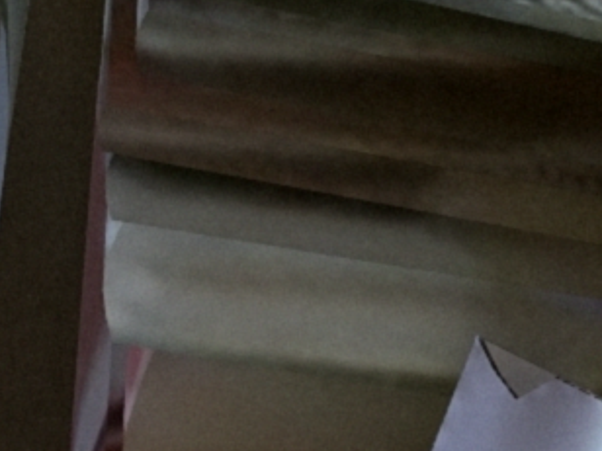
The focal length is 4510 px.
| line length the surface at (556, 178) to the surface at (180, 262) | 3.9 centimeters |
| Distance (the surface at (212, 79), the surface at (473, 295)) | 3.4 centimeters |
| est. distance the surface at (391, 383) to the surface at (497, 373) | 2.3 centimeters |
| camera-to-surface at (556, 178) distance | 41.6 centimeters |
